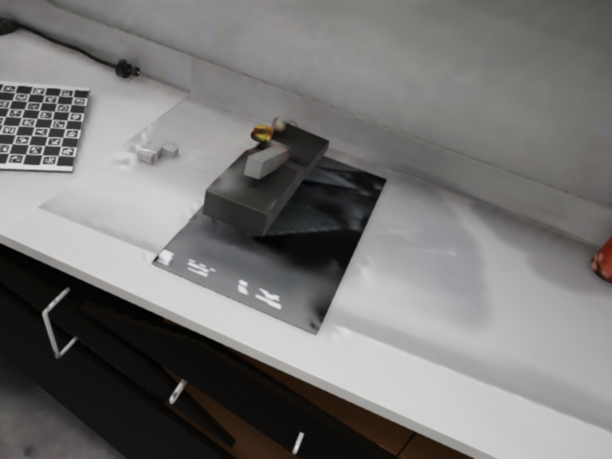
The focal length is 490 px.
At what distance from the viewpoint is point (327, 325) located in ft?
2.716

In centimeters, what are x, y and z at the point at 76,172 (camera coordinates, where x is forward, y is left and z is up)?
(98.4, 46.3, 11.5)

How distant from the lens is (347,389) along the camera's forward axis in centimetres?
74.8

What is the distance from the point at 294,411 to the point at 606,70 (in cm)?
85.9

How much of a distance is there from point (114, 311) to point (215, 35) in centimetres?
69.3

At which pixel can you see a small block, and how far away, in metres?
[155, 150], 1.045 metres

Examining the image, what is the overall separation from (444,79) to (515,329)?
1.751 feet

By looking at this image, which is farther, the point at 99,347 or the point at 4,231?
the point at 99,347

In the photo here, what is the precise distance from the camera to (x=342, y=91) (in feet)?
3.755

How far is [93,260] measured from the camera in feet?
2.735

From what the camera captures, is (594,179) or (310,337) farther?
(594,179)

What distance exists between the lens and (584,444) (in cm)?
75.7

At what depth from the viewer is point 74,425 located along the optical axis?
1458 mm

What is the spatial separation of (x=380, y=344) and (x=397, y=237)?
0.922 feet

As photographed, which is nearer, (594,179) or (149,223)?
(149,223)

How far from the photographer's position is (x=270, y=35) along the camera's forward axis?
3.691 feet

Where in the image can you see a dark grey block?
[247,180]

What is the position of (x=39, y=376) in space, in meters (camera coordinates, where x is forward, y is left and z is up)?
(1.191, 0.650, -0.359)

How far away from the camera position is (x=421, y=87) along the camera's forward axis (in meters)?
1.072
